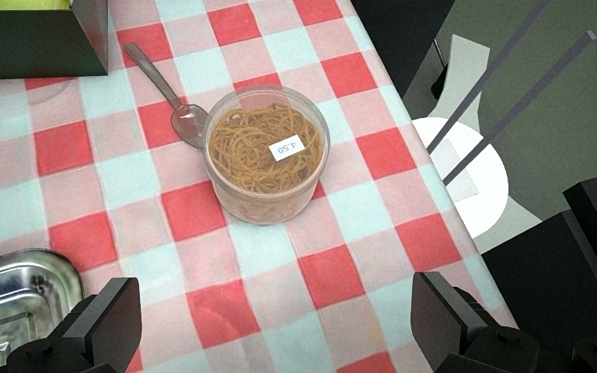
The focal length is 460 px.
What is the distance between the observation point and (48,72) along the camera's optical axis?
37.3cm

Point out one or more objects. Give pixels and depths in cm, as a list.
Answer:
- metal spoon (195, 117): 37.6 cm

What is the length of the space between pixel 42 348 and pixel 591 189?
15.40 inches

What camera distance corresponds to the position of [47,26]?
1.056 ft

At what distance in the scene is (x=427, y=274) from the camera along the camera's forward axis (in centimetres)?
13.9

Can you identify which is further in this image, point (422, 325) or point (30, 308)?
point (30, 308)

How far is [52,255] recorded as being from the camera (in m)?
0.312

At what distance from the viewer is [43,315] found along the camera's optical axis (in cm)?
30.9

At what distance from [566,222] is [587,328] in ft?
0.297

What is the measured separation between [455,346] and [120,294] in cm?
8.8

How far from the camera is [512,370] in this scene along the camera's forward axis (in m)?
0.090

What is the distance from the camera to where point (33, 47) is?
1.123ft

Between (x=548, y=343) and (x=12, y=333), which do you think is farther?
(x=548, y=343)

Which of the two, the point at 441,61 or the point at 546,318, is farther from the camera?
the point at 441,61

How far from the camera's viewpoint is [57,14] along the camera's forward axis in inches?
12.29

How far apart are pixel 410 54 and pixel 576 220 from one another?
0.473 metres

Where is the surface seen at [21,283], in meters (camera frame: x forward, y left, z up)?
(0.311, 0.187, -0.065)

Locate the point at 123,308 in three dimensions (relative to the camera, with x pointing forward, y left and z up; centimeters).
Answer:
(12.7, 4.8, -3.4)
